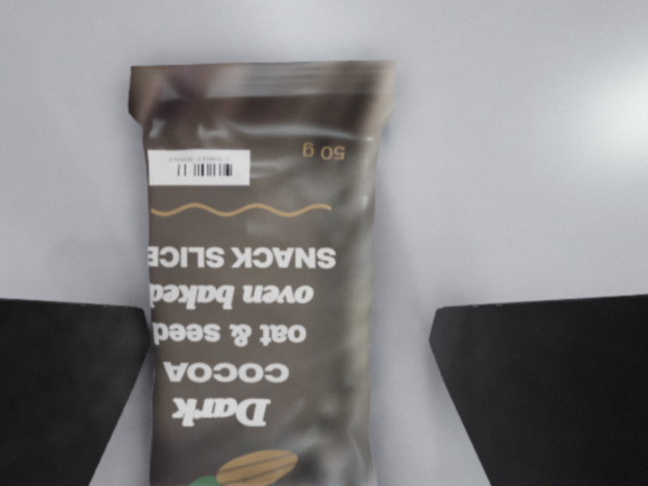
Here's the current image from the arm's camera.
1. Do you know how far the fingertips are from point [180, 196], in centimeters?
4.2 cm
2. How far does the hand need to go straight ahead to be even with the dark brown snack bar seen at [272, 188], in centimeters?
1.3 cm
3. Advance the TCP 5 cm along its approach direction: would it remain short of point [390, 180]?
No
